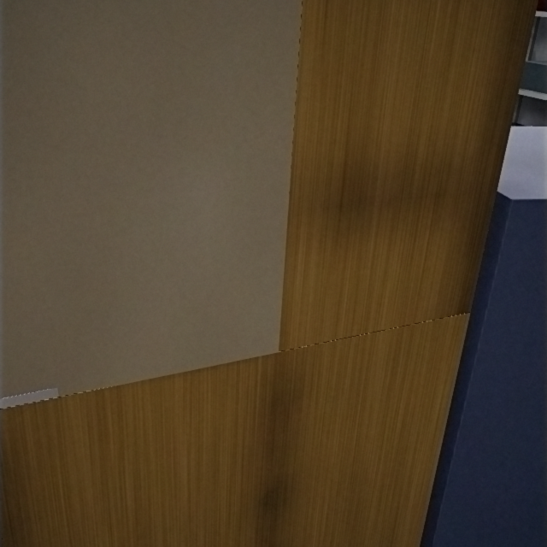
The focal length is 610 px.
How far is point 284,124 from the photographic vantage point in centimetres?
59.7

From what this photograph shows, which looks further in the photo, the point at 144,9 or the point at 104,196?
the point at 104,196

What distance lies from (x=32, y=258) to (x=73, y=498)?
291 mm

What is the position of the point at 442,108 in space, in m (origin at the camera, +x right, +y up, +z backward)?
(0.185, 0.181, -0.671)

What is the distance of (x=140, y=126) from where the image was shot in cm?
53.9

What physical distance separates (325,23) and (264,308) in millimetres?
298

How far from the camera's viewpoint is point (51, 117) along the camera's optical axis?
19.91 inches

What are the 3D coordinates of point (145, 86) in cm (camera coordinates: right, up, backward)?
(-11.0, 16.1, -52.7)

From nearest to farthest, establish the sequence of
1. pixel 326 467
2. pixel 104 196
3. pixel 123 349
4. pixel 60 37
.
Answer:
pixel 60 37, pixel 104 196, pixel 123 349, pixel 326 467

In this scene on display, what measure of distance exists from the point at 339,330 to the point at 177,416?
0.22 metres

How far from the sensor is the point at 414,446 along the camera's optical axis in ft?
2.95

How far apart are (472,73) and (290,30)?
22.9 centimetres

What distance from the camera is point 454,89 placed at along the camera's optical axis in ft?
2.19

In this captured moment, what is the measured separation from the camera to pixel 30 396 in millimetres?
602

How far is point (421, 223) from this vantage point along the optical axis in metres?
0.73

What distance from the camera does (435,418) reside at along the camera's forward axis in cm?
89.4

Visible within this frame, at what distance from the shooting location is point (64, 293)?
573 mm

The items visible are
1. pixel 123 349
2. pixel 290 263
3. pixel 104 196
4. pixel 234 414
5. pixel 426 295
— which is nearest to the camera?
pixel 104 196

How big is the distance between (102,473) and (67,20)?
0.47 m

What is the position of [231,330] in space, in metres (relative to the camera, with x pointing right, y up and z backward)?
(-0.046, -0.062, -0.671)

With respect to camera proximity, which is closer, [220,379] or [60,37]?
[60,37]

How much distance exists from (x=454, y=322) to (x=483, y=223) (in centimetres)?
14.2

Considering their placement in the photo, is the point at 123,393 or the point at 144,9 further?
the point at 123,393
